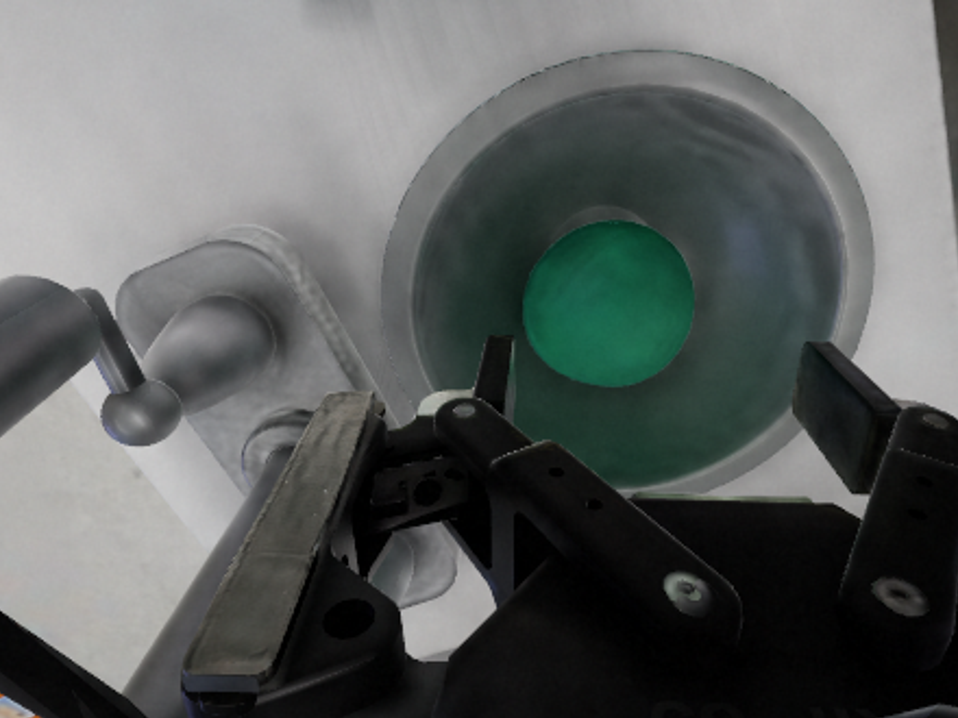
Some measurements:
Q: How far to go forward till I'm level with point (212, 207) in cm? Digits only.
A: 2.9
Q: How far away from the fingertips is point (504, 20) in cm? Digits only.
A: 10.3
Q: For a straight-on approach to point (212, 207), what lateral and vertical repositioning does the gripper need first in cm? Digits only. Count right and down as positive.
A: -13.4, -3.5
